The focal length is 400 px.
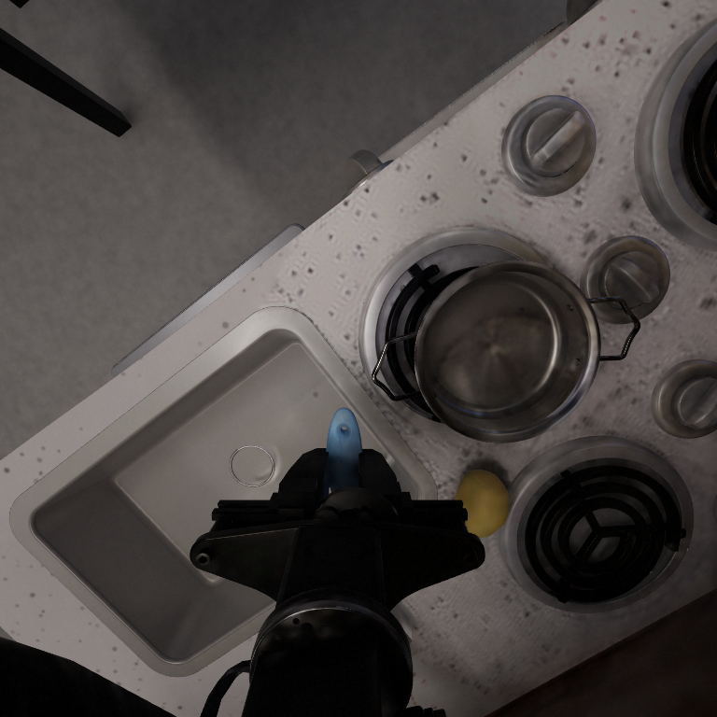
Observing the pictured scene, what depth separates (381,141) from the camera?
0.795 meters

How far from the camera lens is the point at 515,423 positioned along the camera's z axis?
234 millimetres

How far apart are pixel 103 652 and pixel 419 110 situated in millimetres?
908

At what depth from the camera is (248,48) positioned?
76.3cm

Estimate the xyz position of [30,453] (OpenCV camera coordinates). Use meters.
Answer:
(-0.226, 0.065, 0.278)

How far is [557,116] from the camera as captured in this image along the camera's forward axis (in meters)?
0.226

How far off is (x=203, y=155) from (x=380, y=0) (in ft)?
1.433

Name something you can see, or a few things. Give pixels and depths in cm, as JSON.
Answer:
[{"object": "panel knob", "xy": [363, 164], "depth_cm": 27.1}, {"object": "hob knob", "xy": [555, 134], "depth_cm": 21.9}, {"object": "silver metal pot", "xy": [529, 386], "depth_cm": 24.8}]

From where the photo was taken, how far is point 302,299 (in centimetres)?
25.7

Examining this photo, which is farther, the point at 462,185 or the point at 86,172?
the point at 86,172

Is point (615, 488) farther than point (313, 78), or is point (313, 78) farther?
point (313, 78)

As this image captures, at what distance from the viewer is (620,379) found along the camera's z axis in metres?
0.268

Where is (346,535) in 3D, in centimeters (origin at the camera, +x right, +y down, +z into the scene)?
(-0.4, 5.8, 13.2)

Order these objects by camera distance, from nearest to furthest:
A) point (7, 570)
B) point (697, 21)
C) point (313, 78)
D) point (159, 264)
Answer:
point (697, 21) → point (7, 570) → point (313, 78) → point (159, 264)

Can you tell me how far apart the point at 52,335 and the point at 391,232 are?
3.024 feet

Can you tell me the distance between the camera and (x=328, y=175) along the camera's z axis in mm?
808

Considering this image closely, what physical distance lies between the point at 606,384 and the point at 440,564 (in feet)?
0.642

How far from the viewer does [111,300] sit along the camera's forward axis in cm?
85.6
